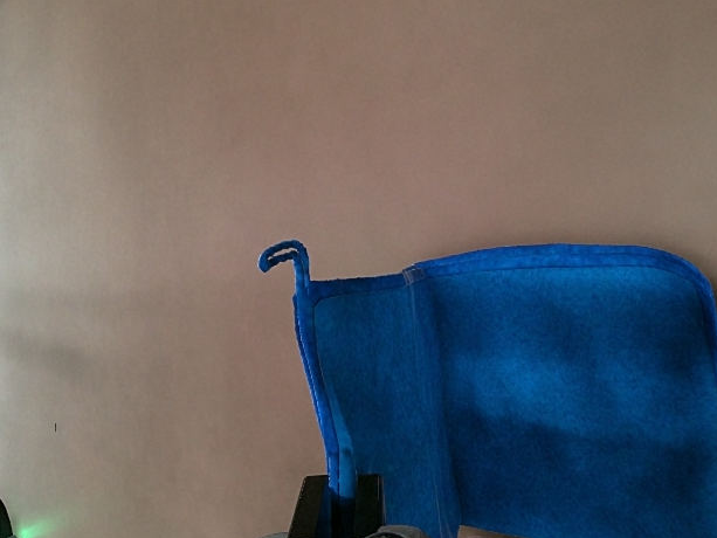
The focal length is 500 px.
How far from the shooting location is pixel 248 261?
0.416 meters

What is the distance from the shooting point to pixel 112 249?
0.590 m

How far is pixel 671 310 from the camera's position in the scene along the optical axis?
0.211 metres

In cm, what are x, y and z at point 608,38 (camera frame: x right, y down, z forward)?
(11.2, -10.3, 22.7)

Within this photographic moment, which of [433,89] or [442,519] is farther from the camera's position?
[433,89]

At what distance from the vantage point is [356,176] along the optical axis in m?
0.332

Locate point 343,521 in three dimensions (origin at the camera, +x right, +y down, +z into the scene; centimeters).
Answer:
(-0.4, 7.0, 13.5)

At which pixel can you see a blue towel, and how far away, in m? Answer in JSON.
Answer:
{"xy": [602, 452], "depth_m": 0.232}

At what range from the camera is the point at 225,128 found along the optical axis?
1.396 feet

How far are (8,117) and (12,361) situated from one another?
42.7cm

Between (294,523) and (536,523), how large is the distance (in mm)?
184

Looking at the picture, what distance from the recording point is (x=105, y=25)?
55.9 cm

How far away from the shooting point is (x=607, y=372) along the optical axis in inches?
8.82

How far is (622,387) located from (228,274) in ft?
1.049

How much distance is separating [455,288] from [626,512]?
13.4cm

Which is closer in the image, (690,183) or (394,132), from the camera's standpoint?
(690,183)

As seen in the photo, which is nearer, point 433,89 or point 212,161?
point 433,89

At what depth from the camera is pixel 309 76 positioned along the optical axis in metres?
0.355
